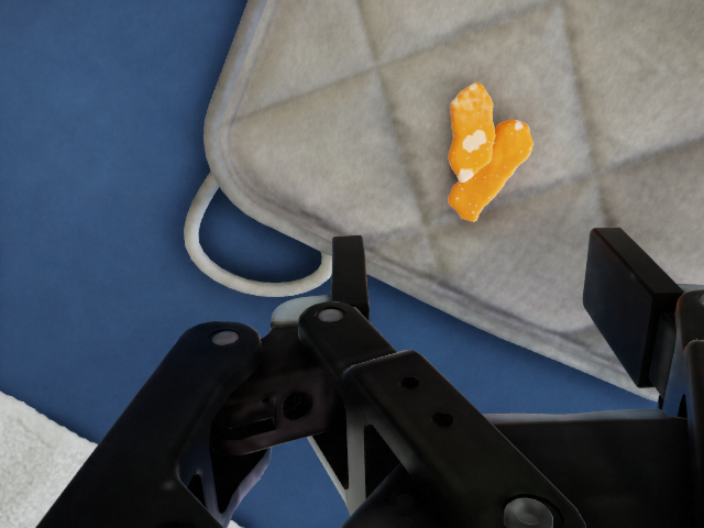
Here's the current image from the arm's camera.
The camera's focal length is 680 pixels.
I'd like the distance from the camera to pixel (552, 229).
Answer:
21.5 cm
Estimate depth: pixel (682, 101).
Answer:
19.9 cm
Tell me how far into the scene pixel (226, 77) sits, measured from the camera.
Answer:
20.4 cm
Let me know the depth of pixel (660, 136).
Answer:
20.4 cm
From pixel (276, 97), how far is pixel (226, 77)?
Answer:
1.6 cm
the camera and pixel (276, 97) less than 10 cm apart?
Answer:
no
